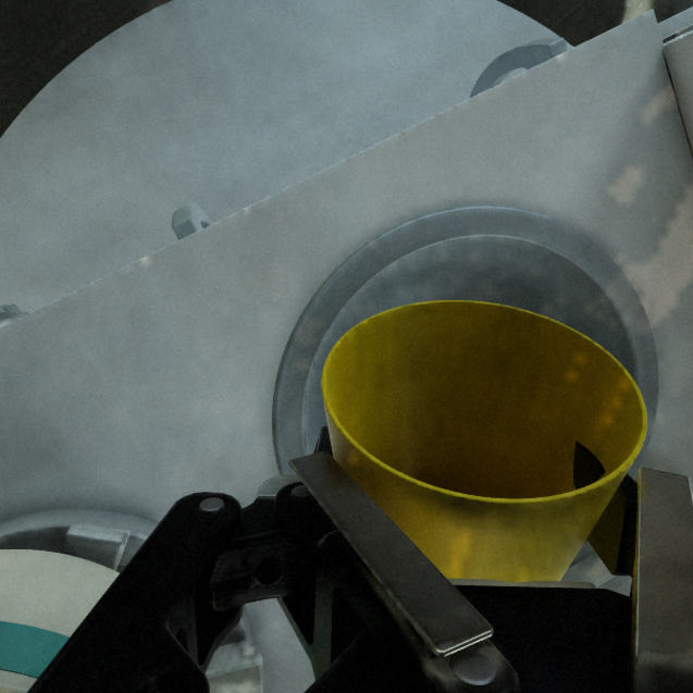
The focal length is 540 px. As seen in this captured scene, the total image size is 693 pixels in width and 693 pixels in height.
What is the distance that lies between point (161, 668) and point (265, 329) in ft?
0.445

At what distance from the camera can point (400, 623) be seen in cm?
7.5

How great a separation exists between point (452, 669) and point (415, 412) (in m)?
0.113

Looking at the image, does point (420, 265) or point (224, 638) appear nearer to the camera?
point (224, 638)

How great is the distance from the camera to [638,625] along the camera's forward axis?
71 millimetres

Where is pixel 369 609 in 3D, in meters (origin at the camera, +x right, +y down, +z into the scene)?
(0.003, 0.039, 0.081)

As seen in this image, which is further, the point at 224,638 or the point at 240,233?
the point at 240,233

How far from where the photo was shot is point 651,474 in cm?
11.2

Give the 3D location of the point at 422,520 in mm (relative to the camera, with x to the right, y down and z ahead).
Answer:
(16, 36, 110)

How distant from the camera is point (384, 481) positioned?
110mm

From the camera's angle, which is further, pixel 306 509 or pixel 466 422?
pixel 466 422

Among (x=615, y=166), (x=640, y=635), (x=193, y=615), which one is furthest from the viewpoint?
(x=615, y=166)

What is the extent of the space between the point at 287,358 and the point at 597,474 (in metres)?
0.111

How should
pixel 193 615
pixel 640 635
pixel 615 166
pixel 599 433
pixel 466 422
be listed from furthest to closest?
pixel 615 166 → pixel 466 422 → pixel 599 433 → pixel 193 615 → pixel 640 635

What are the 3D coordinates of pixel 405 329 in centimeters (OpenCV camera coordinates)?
(1.8, -0.5, 16.3)

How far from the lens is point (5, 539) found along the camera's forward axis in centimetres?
18.9

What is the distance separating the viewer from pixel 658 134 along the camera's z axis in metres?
0.207

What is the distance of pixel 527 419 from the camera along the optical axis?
169 millimetres

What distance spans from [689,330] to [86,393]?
0.243 m

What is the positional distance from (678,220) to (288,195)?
0.159m

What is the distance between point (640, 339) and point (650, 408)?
0.032 m

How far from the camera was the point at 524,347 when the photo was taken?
0.530 ft

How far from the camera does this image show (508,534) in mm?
106
